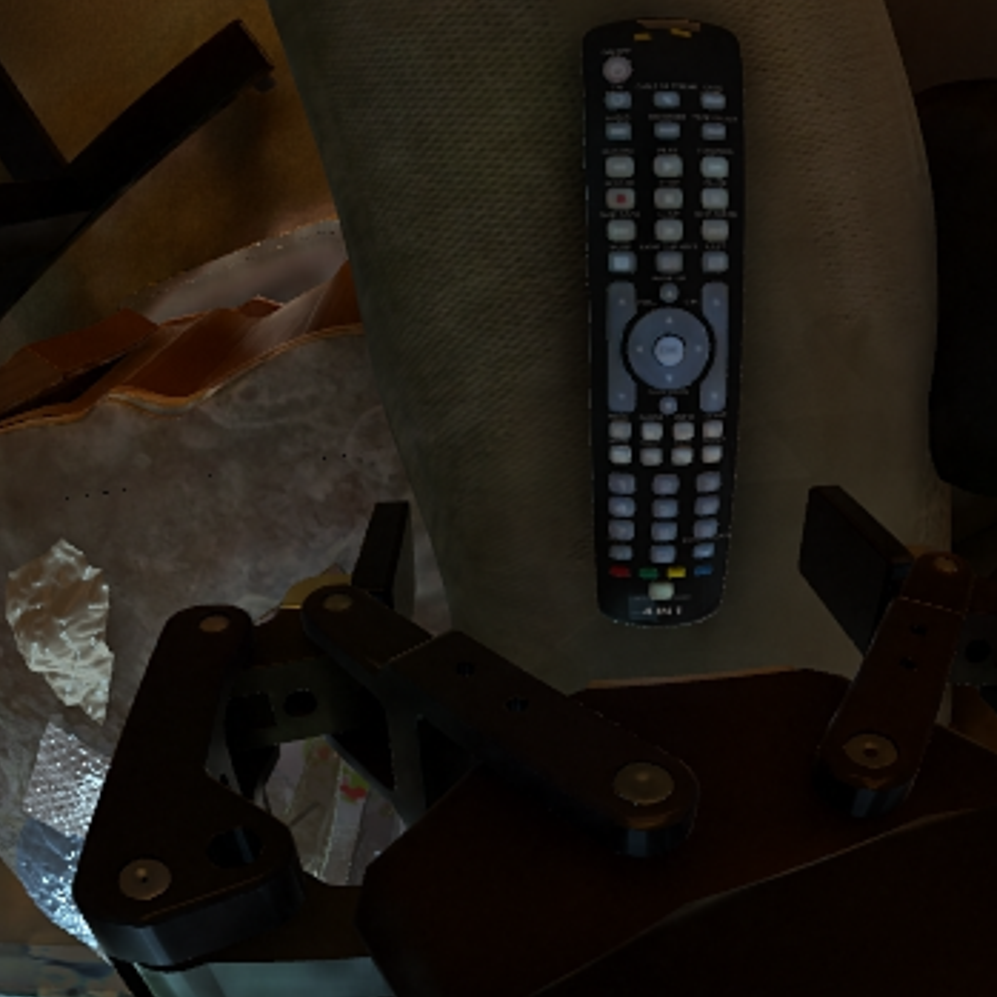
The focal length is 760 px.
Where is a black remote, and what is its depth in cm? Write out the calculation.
Pixel: (681, 447)
Opposite edges: (589, 322), (742, 322)
Size in pixels = 742 − 589 = 153 px
Actual size ≈ 4.8 cm
Distance from the camera = focal length × actual size ÷ size in pixels = 760 × 4.8 ÷ 153 = 23.8 cm
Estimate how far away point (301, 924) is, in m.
0.063
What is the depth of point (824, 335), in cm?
25.9
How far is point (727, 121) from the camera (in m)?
0.209
